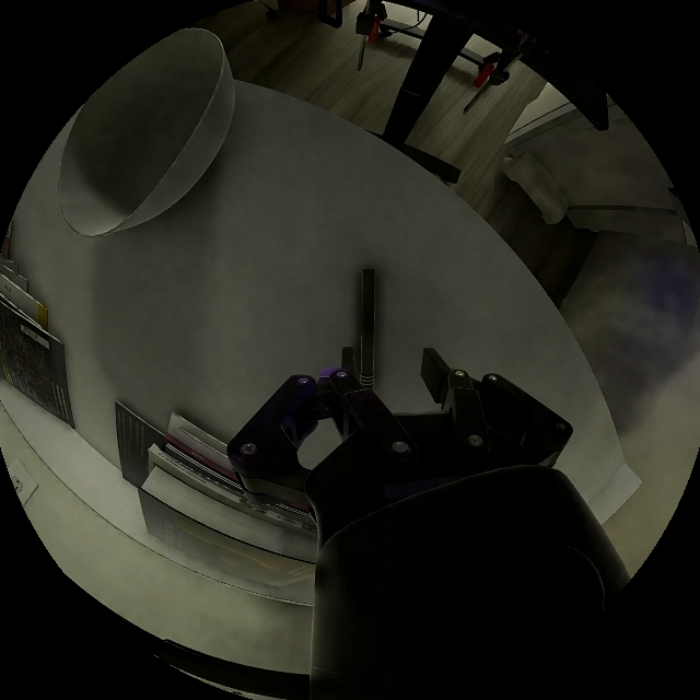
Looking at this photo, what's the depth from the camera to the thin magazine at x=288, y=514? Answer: 23.5 centimetres
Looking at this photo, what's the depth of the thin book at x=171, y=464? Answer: 19.9 centimetres
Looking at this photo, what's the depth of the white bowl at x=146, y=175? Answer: 12.8 centimetres
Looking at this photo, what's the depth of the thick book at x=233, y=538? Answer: 19.0 centimetres
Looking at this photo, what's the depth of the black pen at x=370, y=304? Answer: 17.8 centimetres
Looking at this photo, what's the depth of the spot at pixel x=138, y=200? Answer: 13.3 centimetres
